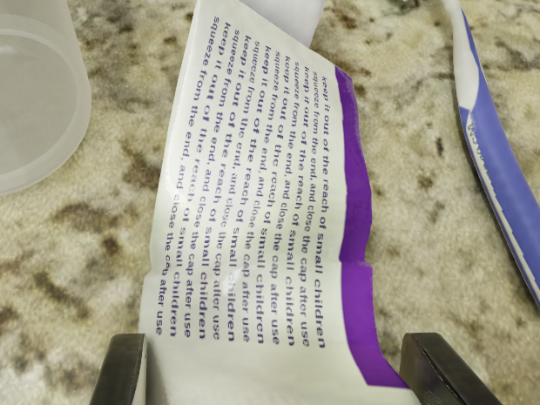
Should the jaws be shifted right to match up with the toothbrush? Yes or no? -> Yes
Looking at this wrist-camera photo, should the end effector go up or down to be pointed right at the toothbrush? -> Up in the wrist-cam view.
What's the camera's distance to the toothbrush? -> Estimated at 155 mm.
